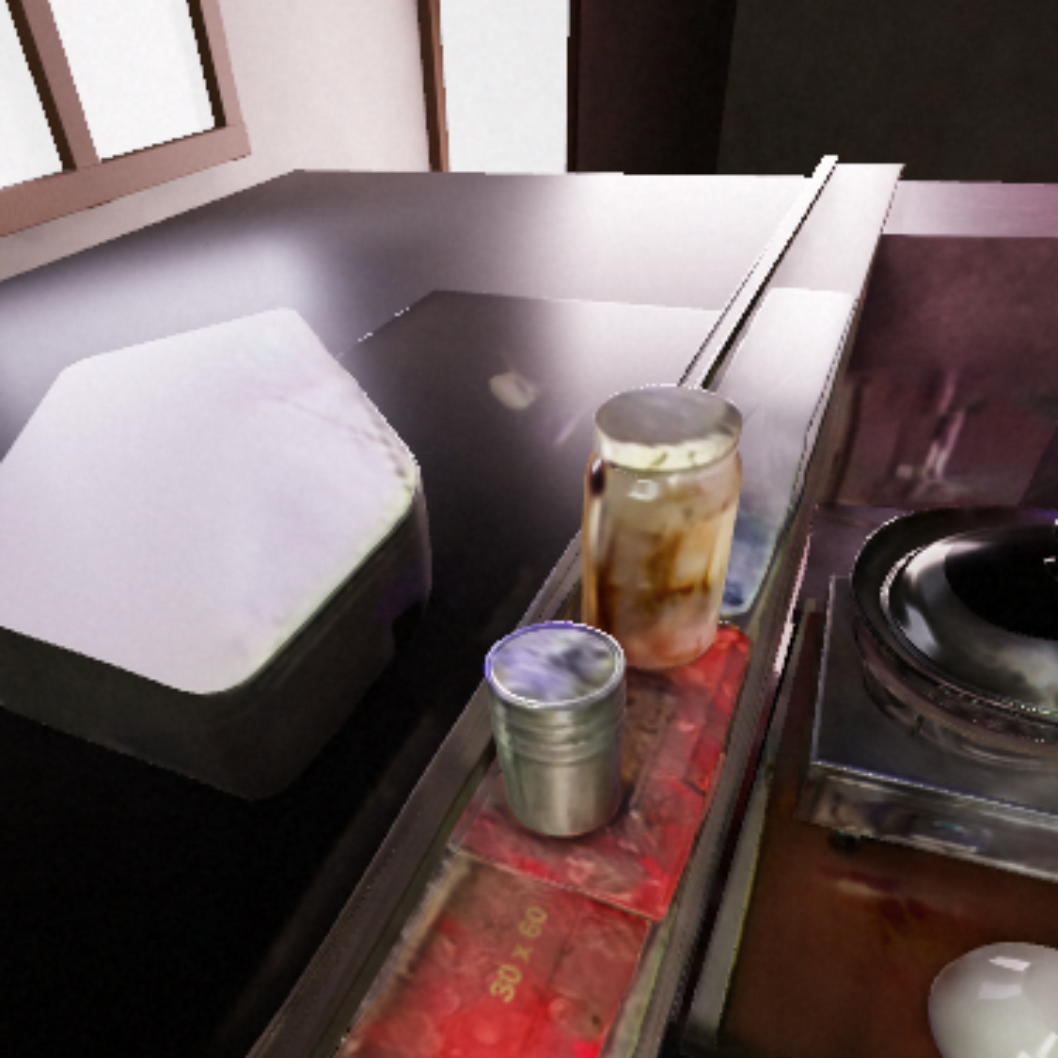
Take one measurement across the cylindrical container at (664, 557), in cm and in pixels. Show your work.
Real span ≈ 6.7 cm
Edges: (581, 556), (727, 559)
Span in pixels = sqrt((727 - 581)^2 + (559 - 556)^2) = 146 px
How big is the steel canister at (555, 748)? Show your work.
Real span ≈ 8.6 cm
Edges: (555, 623), (555, 835)
Span in pixels = 835 - 623 = 212 px
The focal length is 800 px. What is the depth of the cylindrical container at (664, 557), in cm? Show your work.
Distance = focal length * real span / span in pixels = 800 * 6.7 / 146 = 36.7 cm
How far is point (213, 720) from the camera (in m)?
0.32
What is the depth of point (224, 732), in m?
0.32
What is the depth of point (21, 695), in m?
0.39
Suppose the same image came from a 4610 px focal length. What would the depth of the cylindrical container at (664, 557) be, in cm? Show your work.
Distance = focal length * real span / span in pixels = 4610 * 6.7 / 146 = 211.6 cm
